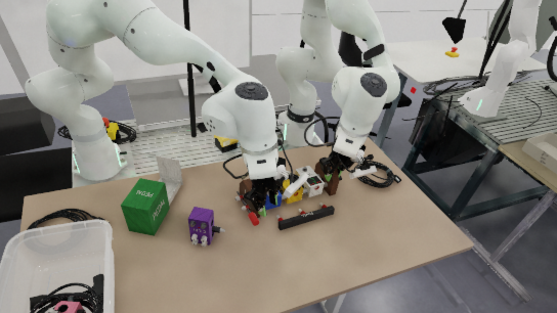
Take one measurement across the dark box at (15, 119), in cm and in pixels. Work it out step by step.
Actual size ≈ 23.8 cm
Endpoints: (11, 98), (22, 151)
Size in the image = √((22 − 11)² + (151 − 98)²) = 54 px
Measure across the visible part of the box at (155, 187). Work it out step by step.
Actual size ≈ 24.6 cm
Endpoints: (131, 231), (172, 158)
Size in the image = √((172 − 131)² + (231 − 158)²) = 84 px
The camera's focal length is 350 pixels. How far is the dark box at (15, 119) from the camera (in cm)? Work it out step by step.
Distance from the camera = focal length × actual size / size in the image = 350 × 23.8 / 54 = 154.3 cm
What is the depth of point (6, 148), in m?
1.460
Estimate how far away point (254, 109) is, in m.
0.709
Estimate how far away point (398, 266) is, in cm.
95.2
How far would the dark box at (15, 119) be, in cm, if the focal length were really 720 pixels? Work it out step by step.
Distance from the camera = focal length × actual size / size in the image = 720 × 23.8 / 54 = 317.3 cm
